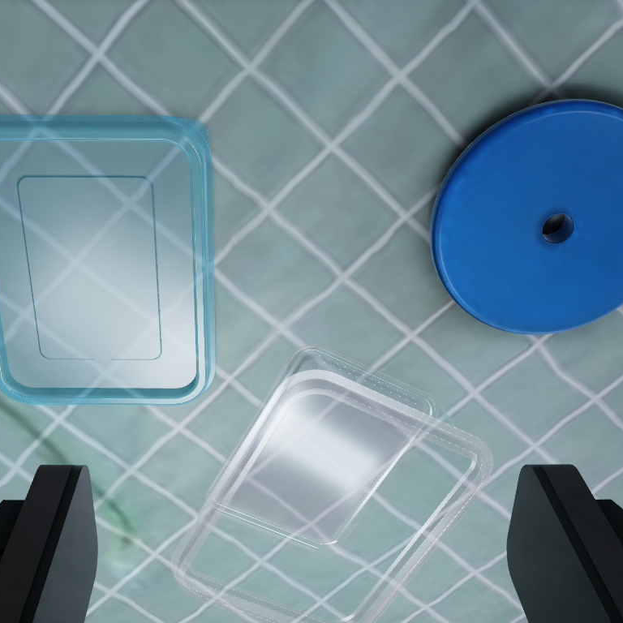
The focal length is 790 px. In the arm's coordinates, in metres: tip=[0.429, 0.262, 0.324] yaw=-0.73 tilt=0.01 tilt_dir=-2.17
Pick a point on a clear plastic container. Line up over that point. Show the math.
Clear plastic container: pixel (398, 467)
Going straight down, the gripper lands at: (271, 131)
Offset right in the picture: about 0.069 m
Offset up in the picture: about -0.177 m
Picture right, in the arm's axes = (cos(yaw), sin(yaw)) = (cos(-0.73), sin(-0.73)) = (0.745, -0.667)
Picture up, in the arm's axes = (-sin(yaw), cos(yaw)) = (0.667, 0.745)
Move = offset right * picture right + offset up * picture up = 0.069 * (0.745, -0.667) + (-0.177) * (0.667, 0.745) = (-0.067, -0.178) m
New position = tip + move = (0.429, 0.262) + (-0.067, -0.178) = (0.362, 0.084) m
Length of the move = sqrt((-0.067)^2 + (-0.178)^2) = 0.190 m
Lined up before the move (within 0.02 m)? 0.190 >= 0.02, so no
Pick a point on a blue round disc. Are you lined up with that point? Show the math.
Blue round disc: pixel (487, 205)
Going straight down, the gripper lands at: (271, 131)
Offset right in the picture: about 0.093 m
Offset up in the picture: about -0.029 m
Picture right, in the arm's axes = (cos(yaw), sin(yaw)) = (cos(-0.73), sin(-0.73)) = (0.745, -0.667)
Picture up, in the arm's axes = (-sin(yaw), cos(yaw)) = (0.667, 0.745)
Move = offset right * picture right + offset up * picture up = 0.093 * (0.745, -0.667) + (-0.029) * (0.667, 0.745) = (0.050, -0.084) m
New position = tip + move = (0.429, 0.262) + (0.050, -0.084) = (0.479, 0.178) m
Length of the move = sqrt(0.050^2 + (-0.084)^2) = 0.098 m
Lined up (within 0.02 m)? 0.098 >= 0.02, so no
